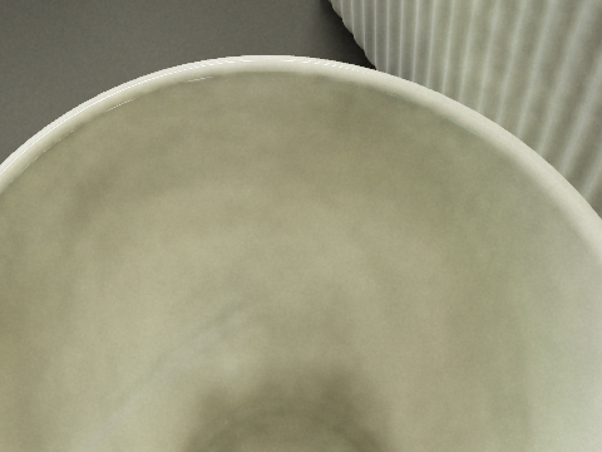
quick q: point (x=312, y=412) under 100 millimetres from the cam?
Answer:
no
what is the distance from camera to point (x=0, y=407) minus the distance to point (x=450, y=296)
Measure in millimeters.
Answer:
-21 millimetres
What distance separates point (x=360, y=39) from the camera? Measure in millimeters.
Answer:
236 millimetres
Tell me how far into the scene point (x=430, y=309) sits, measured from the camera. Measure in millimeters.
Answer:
138 millimetres
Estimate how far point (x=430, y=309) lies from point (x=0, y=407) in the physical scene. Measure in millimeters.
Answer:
66 millimetres
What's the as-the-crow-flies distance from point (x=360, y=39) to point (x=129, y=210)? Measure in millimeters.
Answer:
132 millimetres
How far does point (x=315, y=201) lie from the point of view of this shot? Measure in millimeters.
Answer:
129 millimetres
